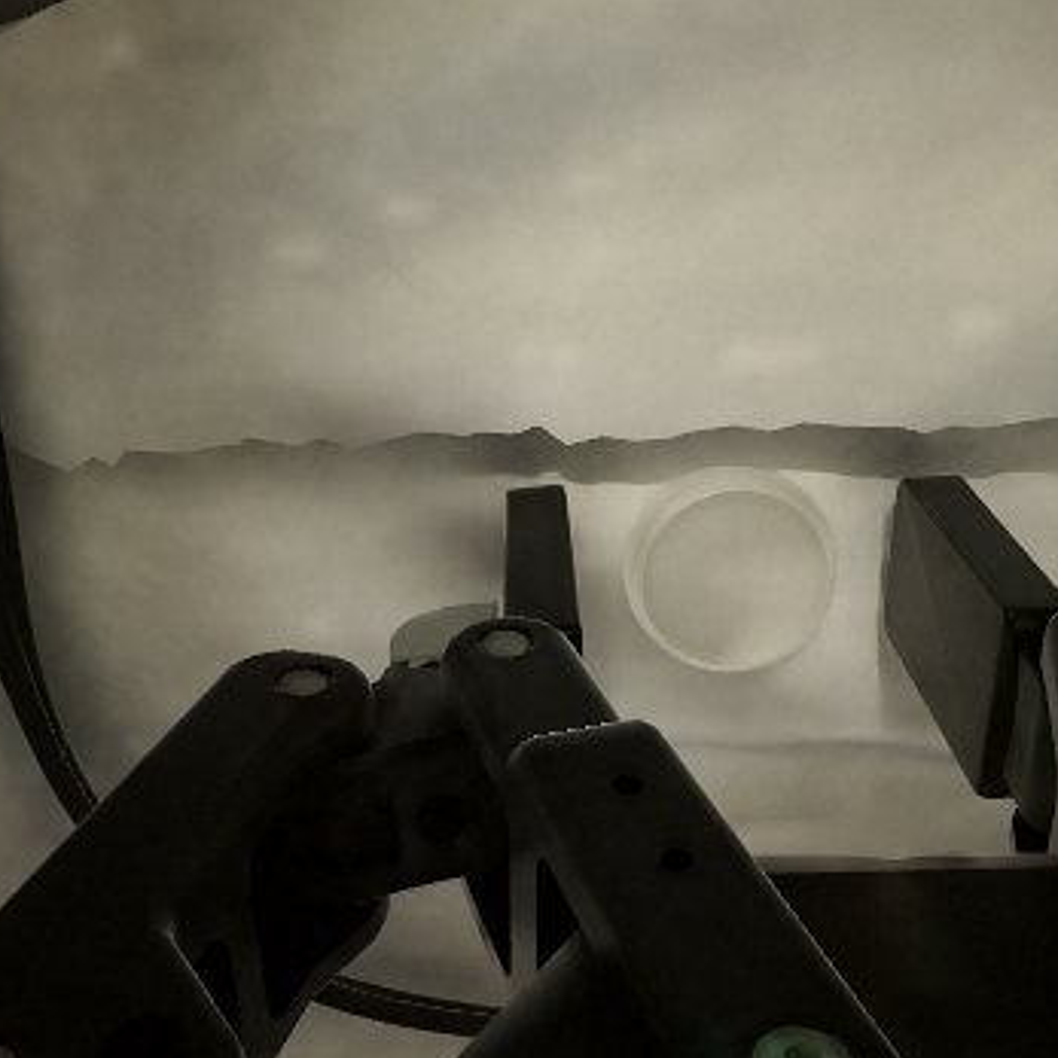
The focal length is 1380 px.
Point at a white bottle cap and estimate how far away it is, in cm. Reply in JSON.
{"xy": [733, 586], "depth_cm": 17.3}
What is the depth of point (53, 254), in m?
0.150
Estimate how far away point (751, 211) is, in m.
0.144
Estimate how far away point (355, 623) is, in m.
0.181
